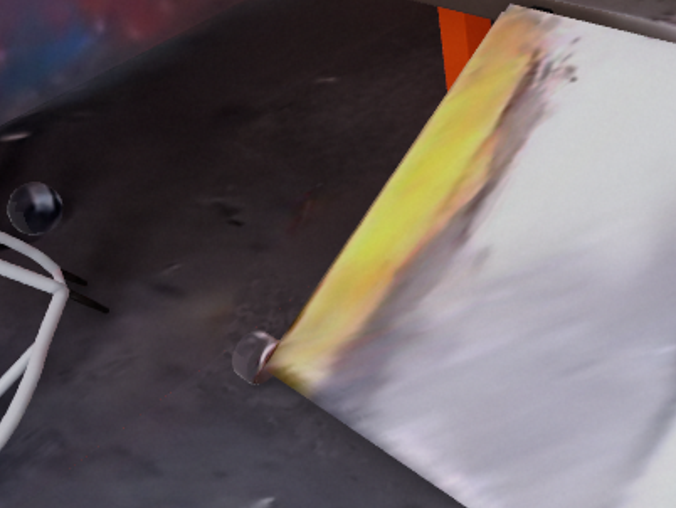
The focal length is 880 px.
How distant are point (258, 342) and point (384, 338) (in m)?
0.100

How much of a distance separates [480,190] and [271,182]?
308 millimetres

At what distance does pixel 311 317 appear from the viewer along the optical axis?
26.05 inches

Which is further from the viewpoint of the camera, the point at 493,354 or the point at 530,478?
the point at 493,354

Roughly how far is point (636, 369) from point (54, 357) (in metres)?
0.468

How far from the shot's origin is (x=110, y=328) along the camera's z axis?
2.475 feet

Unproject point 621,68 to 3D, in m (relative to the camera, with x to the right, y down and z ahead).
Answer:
(0.193, -0.127, 0.611)

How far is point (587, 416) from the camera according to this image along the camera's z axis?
524 millimetres

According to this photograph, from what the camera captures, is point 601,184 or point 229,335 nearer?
point 601,184

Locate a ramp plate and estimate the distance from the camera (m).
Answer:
(507, 296), 0.584 m

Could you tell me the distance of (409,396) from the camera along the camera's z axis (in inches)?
23.24

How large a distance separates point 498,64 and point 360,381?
259 millimetres

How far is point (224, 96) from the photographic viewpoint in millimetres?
1051

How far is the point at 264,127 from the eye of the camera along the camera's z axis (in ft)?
3.202

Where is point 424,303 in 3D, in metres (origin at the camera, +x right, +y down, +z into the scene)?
(0.060, 0.034, 0.615)

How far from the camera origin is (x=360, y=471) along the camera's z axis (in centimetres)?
59.8

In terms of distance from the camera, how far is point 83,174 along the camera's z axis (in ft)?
3.175

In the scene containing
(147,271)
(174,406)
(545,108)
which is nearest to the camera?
(545,108)
